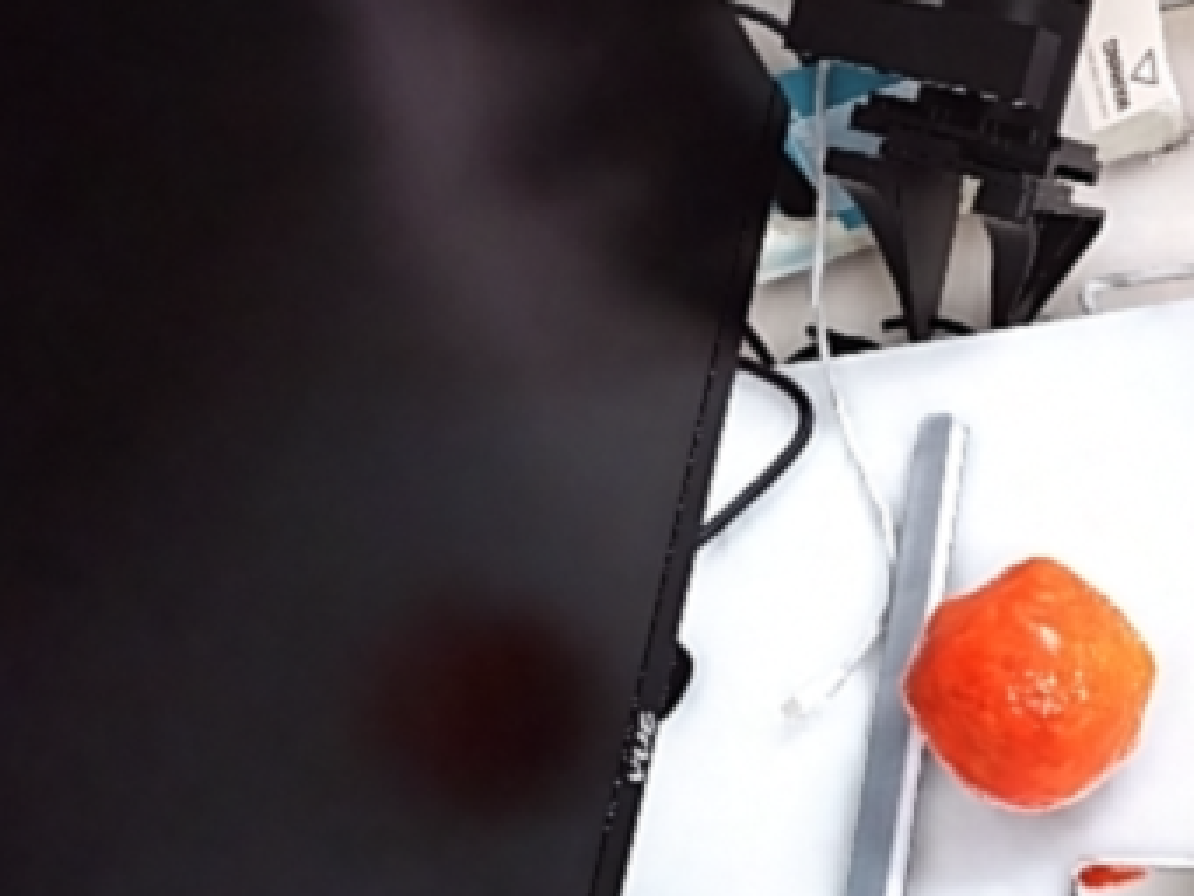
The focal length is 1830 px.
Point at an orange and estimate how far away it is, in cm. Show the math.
Location: (1048, 726)
Edge pixels: (956, 595), (1108, 776)
Apparent span = √((1108 - 956)² + (776 - 595)²) = 236 px
Real span ≈ 6.9 cm
Depth = focal length × real span / apparent span = 1830 × 6.9 / 236 = 53.5 cm
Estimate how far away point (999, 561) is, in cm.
64.2
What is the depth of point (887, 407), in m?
0.71
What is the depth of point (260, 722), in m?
0.40
